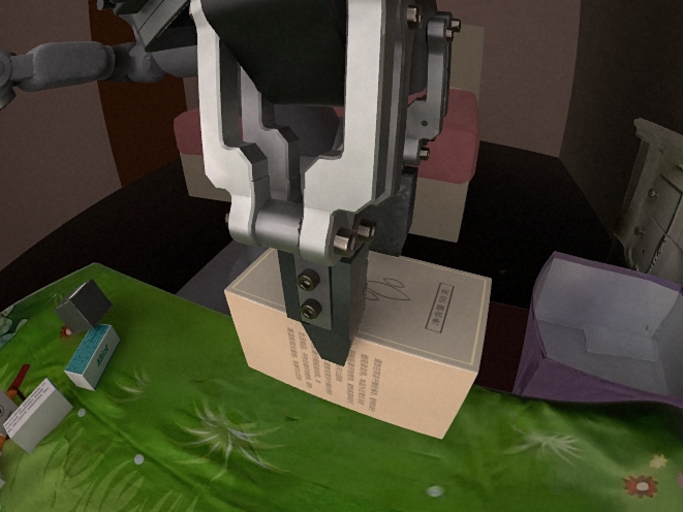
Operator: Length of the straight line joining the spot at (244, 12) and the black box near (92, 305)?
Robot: 0.348 meters
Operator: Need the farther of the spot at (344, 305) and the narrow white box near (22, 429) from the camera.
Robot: the narrow white box near (22, 429)
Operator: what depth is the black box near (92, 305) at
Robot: 0.276 meters
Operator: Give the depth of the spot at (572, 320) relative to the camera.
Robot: 0.469 meters
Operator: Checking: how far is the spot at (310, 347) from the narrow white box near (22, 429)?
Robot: 0.301 meters
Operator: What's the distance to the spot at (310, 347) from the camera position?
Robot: 0.117 meters
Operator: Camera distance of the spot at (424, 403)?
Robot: 0.108 meters
